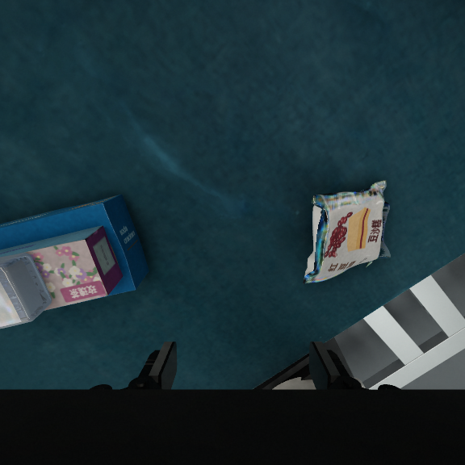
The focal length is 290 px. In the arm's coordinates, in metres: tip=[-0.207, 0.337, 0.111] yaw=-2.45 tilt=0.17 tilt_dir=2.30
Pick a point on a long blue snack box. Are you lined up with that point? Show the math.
Long blue snack box: pixel (77, 215)
Where the gripper would land: (239, 252)
Gap right in the picture: about -0.162 m
Gap up in the picture: about 0.060 m
Picture right, in the arm's axes = (cos(yaw), sin(yaw)) = (cos(-2.45), sin(-2.45)) = (-0.770, -0.638)
Picture up, in the arm's axes = (-sin(yaw), cos(yaw)) = (0.638, -0.770)
Move = gap right * picture right + gap up * picture up = -0.162 * (-0.770, -0.638) + 0.060 * (0.638, -0.770) = (0.163, 0.057) m
New position = tip + move = (-0.207, 0.337) + (0.163, 0.057) = (-0.044, 0.394) m
Distance to move = sqrt(0.163^2 + 0.057^2) = 0.173 m
Lined up (within 0.02 m)? 0.173 >= 0.02, so no
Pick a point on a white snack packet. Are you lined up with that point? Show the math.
White snack packet: pixel (340, 226)
Where the gripper would land: (239, 252)
Gap right in the picture: about 0.104 m
Gap up in the picture: about 0.047 m
Picture right, in the arm's axes = (cos(yaw), sin(yaw)) = (cos(-2.45), sin(-2.45)) = (-0.770, -0.638)
Picture up, in the arm's axes = (-sin(yaw), cos(yaw)) = (0.638, -0.770)
Move = gap right * picture right + gap up * picture up = 0.104 * (-0.770, -0.638) + 0.047 * (0.638, -0.770) = (-0.050, -0.103) m
New position = tip + move = (-0.207, 0.337) + (-0.050, -0.103) = (-0.257, 0.234) m
Distance to move = sqrt((-0.050)^2 + (-0.103)^2) = 0.114 m
Lined up (within 0.02 m)? 0.114 >= 0.02, so no
